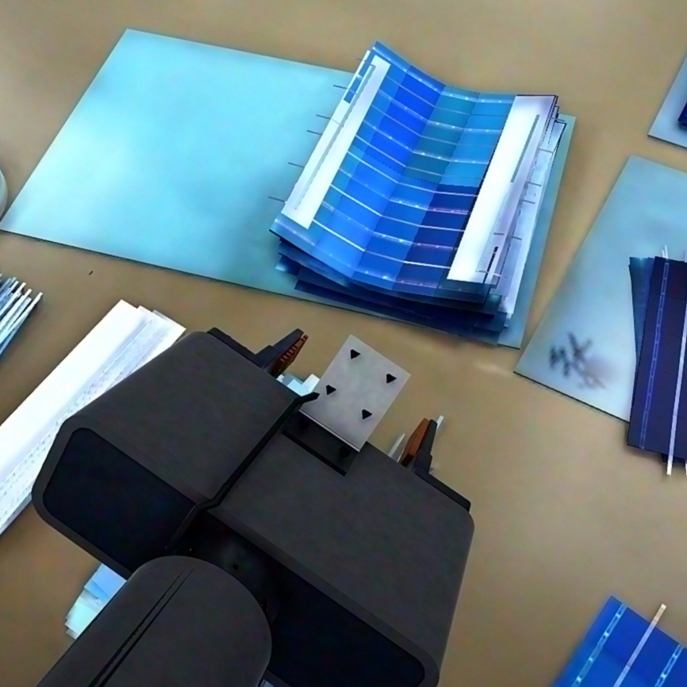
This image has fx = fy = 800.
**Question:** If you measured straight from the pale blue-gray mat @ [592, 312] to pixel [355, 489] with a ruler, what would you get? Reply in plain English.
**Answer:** As the crow flies, the pale blue-gray mat @ [592, 312] to pixel [355, 489] is 36.5 centimeters.

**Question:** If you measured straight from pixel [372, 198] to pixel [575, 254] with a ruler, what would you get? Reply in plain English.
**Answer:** As the crow flies, pixel [372, 198] to pixel [575, 254] is 16.2 centimeters.

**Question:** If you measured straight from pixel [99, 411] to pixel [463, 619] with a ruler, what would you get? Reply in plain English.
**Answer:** As the crow flies, pixel [99, 411] to pixel [463, 619] is 31.5 centimeters.

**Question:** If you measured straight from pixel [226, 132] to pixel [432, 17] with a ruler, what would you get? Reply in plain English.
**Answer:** As the crow flies, pixel [226, 132] to pixel [432, 17] is 24.0 centimeters.

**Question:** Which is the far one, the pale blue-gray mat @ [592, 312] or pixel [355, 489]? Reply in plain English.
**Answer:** Of the pale blue-gray mat @ [592, 312] and pixel [355, 489], the more remote from the camera is the pale blue-gray mat @ [592, 312].

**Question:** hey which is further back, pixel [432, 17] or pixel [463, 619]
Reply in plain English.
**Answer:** From the camera's viewpoint, the farther of pixel [432, 17] and pixel [463, 619] is pixel [432, 17].

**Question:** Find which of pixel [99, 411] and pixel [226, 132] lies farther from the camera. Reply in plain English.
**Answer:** Comparing how far pixel [99, 411] and pixel [226, 132] are from the camera, the farther is pixel [226, 132].

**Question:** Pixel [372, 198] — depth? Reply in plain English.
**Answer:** The z-distance from the camera to pixel [372, 198] is 62.4 centimeters.

